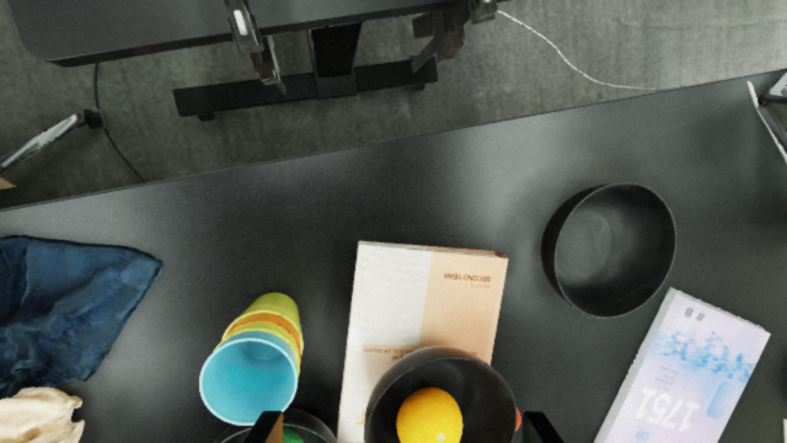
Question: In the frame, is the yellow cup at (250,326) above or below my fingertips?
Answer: In the frame, the yellow cup at (250,326) is above the fingertips.

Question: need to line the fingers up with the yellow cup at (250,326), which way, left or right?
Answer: Left, as far as I can tell.

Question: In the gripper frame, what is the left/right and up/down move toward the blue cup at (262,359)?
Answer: The sideways and vertical offset from the gripper's axis to the blue cup at (262,359) is 5.6 in left and 3.2 in down.

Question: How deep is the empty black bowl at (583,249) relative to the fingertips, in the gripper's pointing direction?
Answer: The empty black bowl at (583,249) is 13.8 in ahead.

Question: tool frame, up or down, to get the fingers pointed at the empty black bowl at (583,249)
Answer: For pointing at the empty black bowl at (583,249), the required vertical shift in the gripper frame is up.

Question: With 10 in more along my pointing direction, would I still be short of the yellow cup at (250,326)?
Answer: No.

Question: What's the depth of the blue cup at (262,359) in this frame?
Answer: Around 14.7 in.

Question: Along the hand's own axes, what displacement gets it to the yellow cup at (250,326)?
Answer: In the end effector's own frame, reaching the yellow cup at (250,326) takes a move of 5.1 in left, 0.9 in down and 6.7 in forward.

